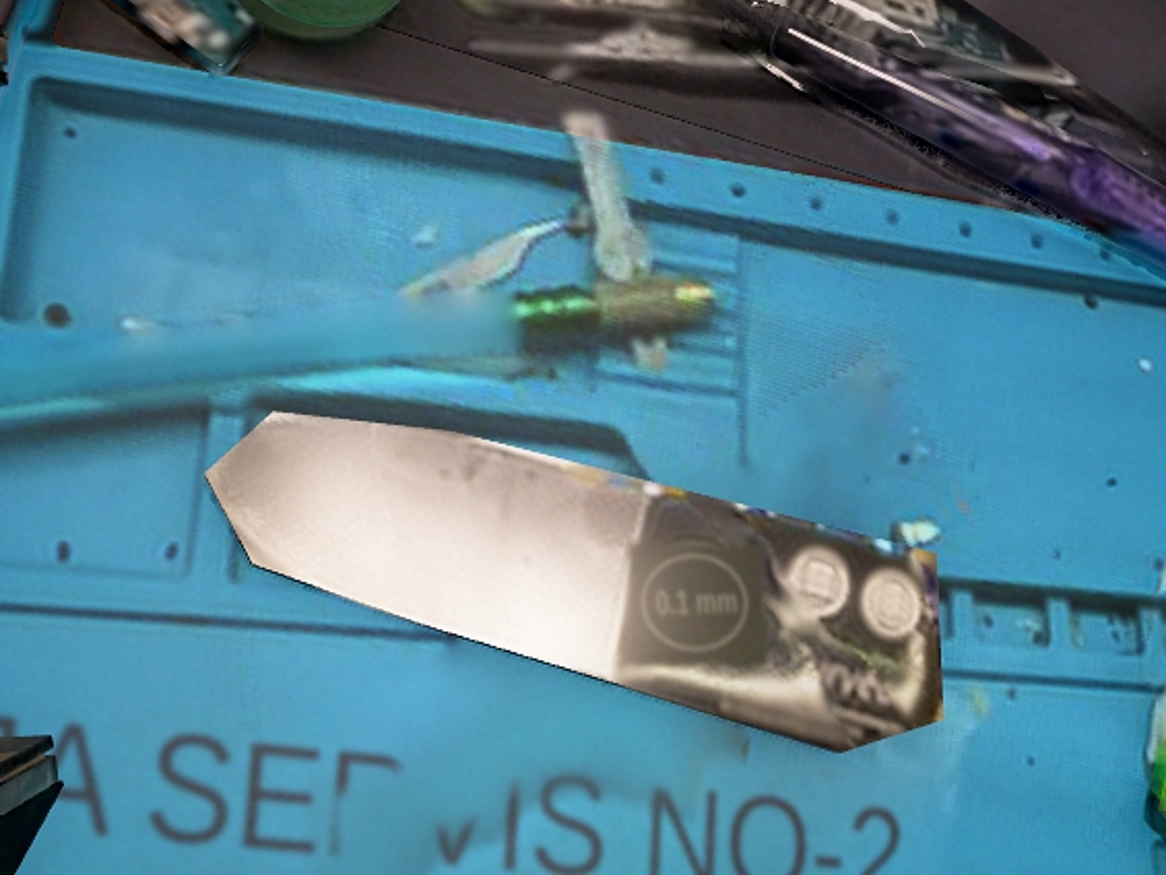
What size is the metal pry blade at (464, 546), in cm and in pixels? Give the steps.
Real span ≈ 12.1 cm
Opposite edges: (206, 482), (940, 666)
Span in pixels = √((940 - 206)² + (666 - 482)²) = 757 px
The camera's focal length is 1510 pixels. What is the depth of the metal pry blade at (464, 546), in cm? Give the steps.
Depth = focal length · real span / span in pixels = 1510 · 12.1 / 757 = 24.1 cm
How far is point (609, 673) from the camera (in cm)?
23.3
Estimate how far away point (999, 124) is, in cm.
28.2
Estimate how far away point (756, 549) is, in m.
0.25
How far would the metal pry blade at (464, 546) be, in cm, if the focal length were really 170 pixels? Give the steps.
Depth = focal length · real span / span in pixels = 170 · 12.1 / 757 = 2.7 cm
